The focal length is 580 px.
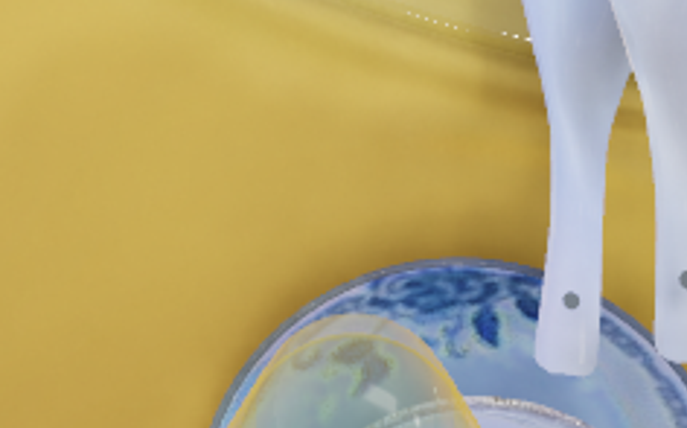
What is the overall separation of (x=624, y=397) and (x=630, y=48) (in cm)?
11.5

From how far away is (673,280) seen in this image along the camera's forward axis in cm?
13.3

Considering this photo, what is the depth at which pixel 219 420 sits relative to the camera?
18.8cm

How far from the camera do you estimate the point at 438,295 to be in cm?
19.2

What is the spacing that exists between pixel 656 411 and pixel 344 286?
0.11 meters

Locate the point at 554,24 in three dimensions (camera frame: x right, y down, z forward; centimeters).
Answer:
(5.9, -5.4, 16.0)

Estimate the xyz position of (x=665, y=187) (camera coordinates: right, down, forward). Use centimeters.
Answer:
(7.3, -0.7, 13.4)

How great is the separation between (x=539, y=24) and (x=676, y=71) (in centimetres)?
3.6

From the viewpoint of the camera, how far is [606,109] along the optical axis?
0.15m

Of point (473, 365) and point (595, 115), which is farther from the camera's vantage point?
point (473, 365)

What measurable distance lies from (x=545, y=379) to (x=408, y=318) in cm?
4.9

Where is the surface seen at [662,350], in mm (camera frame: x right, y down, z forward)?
(69, 29, 132)

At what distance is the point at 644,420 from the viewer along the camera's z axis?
0.20m

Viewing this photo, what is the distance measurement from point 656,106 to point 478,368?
0.10 meters

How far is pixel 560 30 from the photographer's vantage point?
16.1cm

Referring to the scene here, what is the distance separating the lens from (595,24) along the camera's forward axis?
161 millimetres

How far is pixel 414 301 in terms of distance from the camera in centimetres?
19.3

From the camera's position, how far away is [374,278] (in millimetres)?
181

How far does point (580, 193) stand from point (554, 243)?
1.6 cm

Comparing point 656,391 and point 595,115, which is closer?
point 595,115
